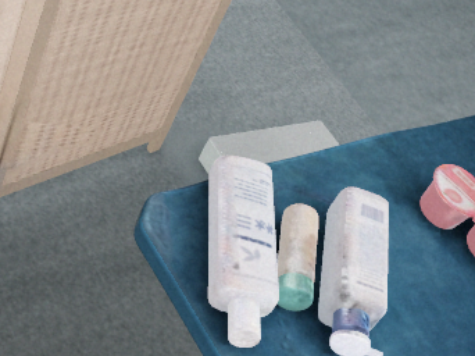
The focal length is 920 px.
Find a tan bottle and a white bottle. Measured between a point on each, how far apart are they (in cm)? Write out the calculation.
Tan bottle: at (292, 228), depth ≈ 95.3 cm
White bottle: at (349, 262), depth ≈ 91.4 cm
Offset across the image ≈ 5.9 cm
Depth offset = 95.3 - 91.4 = 3.9 cm
Straight-line distance = sqrt(offset across the image^2 + depth offset^2) = sqrt(5.9^2 + 3.9^2) = 7.1 cm
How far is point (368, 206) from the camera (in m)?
0.975
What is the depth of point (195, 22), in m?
1.743
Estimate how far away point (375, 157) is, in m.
1.125
